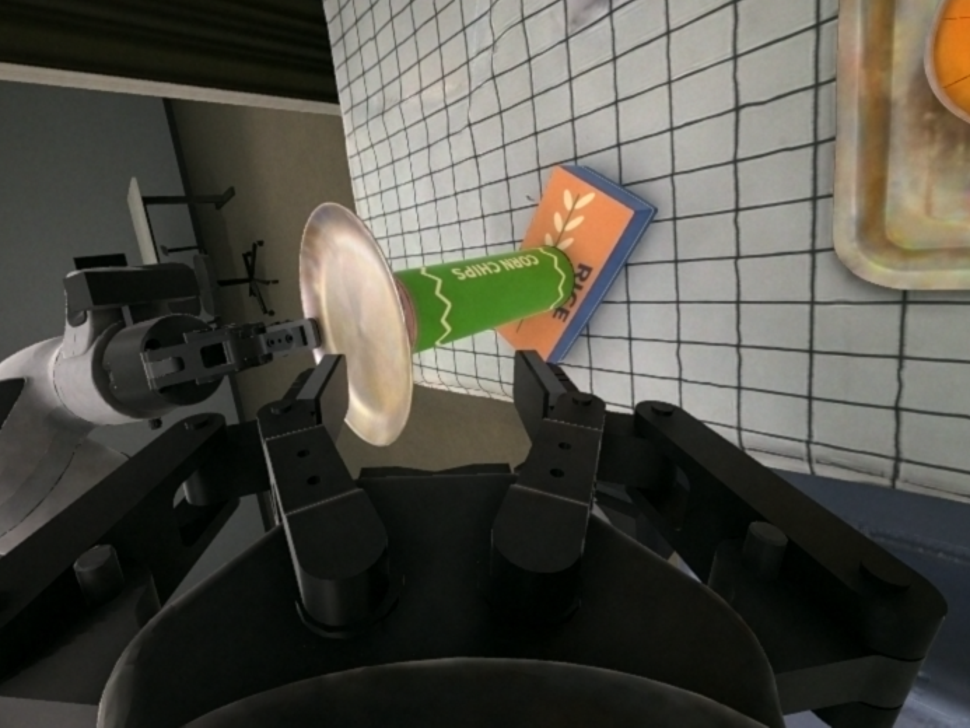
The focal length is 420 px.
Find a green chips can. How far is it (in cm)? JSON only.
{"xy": [451, 314], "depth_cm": 31.5}
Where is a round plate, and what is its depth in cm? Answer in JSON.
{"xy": [370, 319], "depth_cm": 23.0}
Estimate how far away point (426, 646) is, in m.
0.052
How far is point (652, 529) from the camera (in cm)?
51.9
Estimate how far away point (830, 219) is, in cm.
30.1
